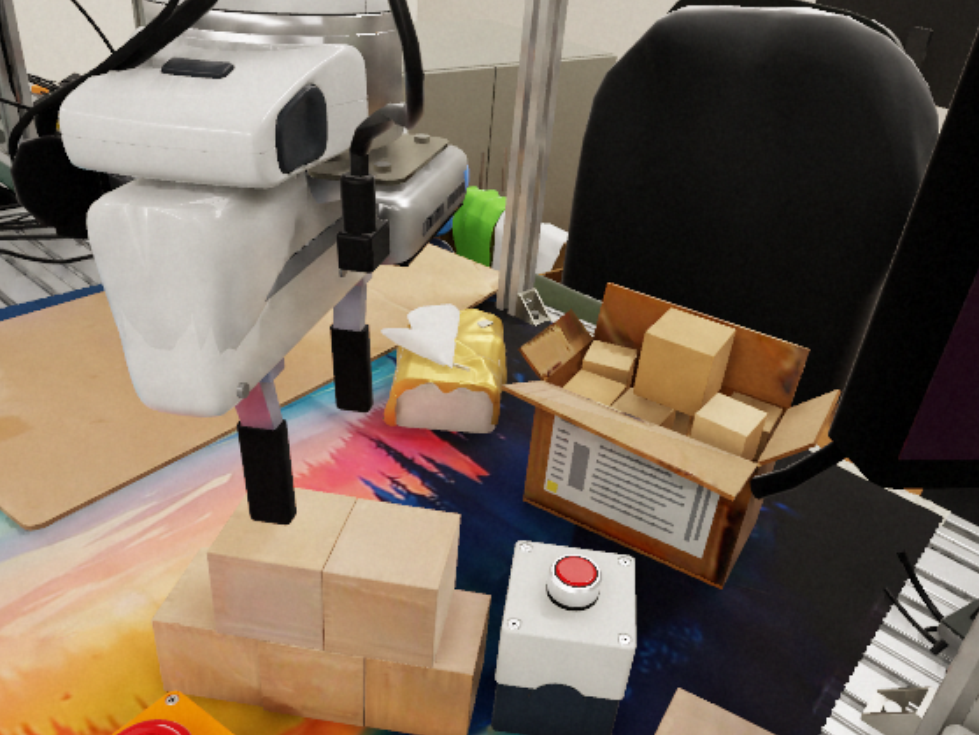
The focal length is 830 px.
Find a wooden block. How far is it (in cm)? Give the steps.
Location: (188, 637)
Edge pixels: (191, 559), (216, 699)
Apparent span = sqrt((216 - 191)^2 + (699 - 559)^2) = 142 px
Actual span ≈ 8.0 cm
Distance from the camera = focal length * actual span / apparent span = 830 * 8.0 / 142 = 46.8 cm
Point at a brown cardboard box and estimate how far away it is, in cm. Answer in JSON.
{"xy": [621, 486], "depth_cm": 60.5}
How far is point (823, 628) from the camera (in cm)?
58.3
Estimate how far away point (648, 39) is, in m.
1.353
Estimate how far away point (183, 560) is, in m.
0.560
